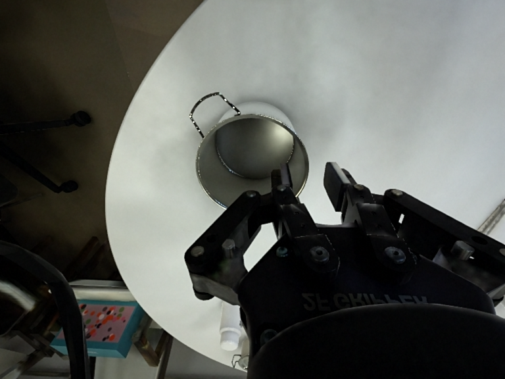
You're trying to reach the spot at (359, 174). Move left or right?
right
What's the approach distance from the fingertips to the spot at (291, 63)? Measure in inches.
2.9 in
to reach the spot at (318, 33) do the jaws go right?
yes
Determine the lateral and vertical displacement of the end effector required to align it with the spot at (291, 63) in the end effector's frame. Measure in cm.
left: 1.0 cm, up: 7.5 cm
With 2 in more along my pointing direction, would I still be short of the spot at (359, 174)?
yes
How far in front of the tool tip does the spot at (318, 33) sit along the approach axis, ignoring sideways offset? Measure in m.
0.073 m
